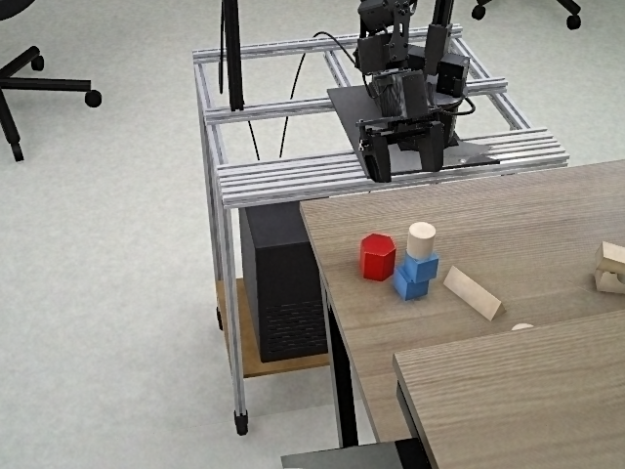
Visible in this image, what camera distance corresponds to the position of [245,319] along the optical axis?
163.2cm

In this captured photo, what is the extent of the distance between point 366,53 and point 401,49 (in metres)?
0.035

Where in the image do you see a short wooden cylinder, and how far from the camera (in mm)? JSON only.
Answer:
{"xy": [418, 249], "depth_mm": 856}

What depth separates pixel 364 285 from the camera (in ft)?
3.009

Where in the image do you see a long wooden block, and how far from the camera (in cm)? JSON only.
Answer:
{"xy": [616, 262], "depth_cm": 88.6}

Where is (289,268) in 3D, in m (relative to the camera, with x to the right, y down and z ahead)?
(-0.041, 0.060, 1.392)

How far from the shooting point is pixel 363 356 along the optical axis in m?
0.834

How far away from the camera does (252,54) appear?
1408 millimetres

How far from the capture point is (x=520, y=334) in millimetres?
676

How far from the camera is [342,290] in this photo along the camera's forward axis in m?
0.911

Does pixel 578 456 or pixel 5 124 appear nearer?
pixel 578 456

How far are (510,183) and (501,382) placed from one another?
1.621ft

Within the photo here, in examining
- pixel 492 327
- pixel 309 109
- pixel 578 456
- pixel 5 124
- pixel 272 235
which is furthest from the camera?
pixel 5 124

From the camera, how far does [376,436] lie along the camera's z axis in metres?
0.763

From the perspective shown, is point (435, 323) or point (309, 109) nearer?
point (435, 323)

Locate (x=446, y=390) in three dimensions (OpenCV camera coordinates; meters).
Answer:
(0.107, 0.124, 0.628)

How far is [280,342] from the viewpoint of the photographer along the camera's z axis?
4.942 feet

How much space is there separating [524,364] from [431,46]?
548 millimetres

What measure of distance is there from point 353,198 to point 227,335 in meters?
0.648

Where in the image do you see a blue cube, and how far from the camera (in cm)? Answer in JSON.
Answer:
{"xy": [409, 291], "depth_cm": 89.0}
